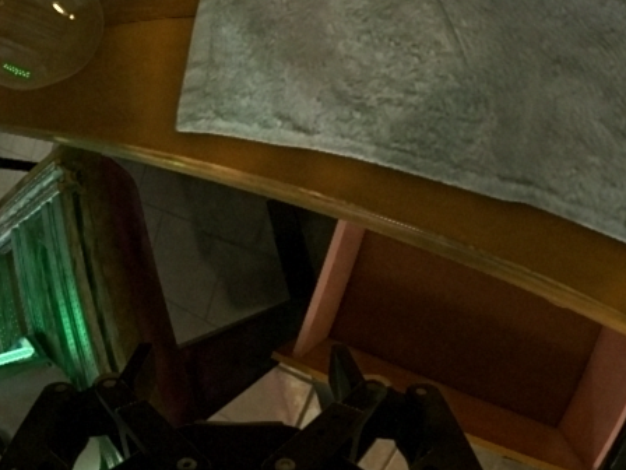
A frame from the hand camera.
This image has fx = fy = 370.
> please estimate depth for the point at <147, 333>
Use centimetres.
34.3 centimetres
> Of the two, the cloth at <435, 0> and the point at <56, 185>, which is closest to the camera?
the cloth at <435, 0>
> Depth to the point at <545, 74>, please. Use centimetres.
12.0 centimetres
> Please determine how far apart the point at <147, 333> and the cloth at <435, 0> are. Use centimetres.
36.7 centimetres
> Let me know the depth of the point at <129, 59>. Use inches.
7.3 inches
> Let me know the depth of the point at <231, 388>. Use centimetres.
46.1 centimetres
